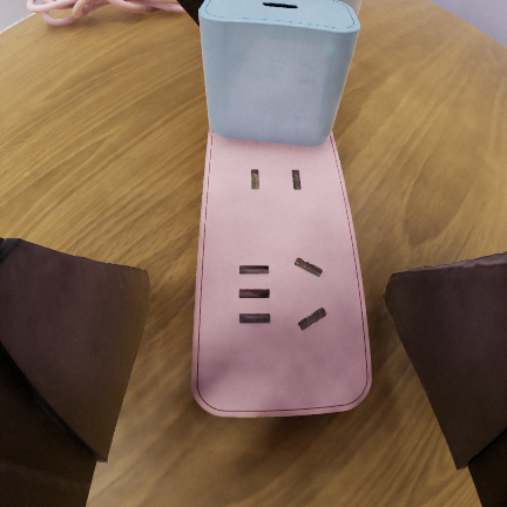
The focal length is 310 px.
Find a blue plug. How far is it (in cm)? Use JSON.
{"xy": [269, 51], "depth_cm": 7.0}
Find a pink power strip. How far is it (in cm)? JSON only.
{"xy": [295, 268], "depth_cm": 7.9}
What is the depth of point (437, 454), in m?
0.073
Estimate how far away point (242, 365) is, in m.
0.067
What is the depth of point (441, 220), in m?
0.121
